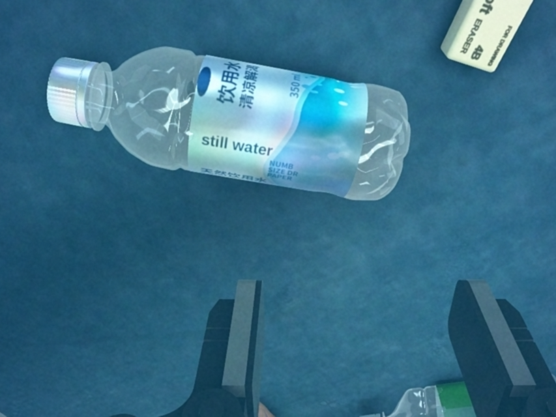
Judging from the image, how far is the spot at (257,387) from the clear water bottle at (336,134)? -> It's about 132 millimetres.
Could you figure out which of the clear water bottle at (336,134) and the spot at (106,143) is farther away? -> The spot at (106,143) is more distant.
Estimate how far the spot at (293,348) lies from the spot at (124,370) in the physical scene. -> Close to 134 millimetres.
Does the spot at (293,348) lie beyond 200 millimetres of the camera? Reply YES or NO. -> YES
